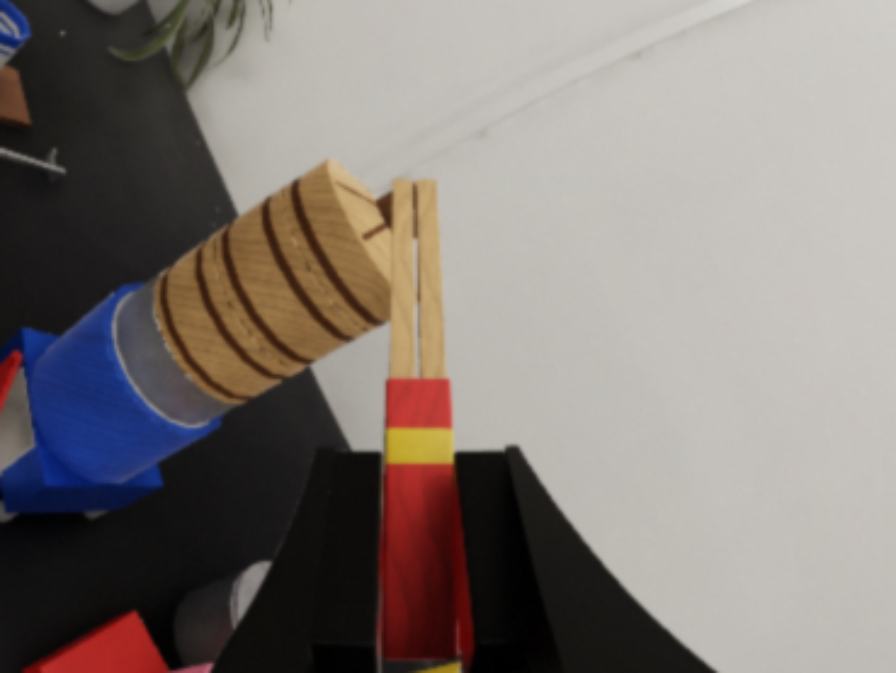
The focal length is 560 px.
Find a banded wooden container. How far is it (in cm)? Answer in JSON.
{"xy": [180, 290], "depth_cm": 21.6}
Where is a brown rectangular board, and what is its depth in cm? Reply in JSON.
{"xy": [6, 86], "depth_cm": 36.9}
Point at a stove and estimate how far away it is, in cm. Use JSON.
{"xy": [64, 402], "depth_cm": 22.8}
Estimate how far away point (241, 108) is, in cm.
74.5
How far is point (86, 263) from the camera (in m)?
0.413
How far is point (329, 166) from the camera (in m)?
0.209
